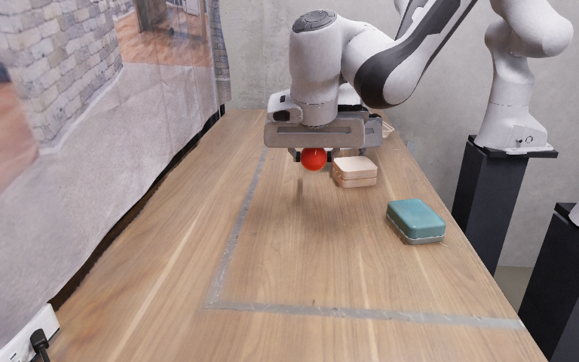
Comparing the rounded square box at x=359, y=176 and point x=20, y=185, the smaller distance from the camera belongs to point x=20, y=185.
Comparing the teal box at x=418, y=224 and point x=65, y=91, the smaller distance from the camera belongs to point x=65, y=91.
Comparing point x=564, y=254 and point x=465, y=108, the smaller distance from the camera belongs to point x=564, y=254.
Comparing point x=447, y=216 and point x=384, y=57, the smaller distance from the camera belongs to point x=384, y=57.
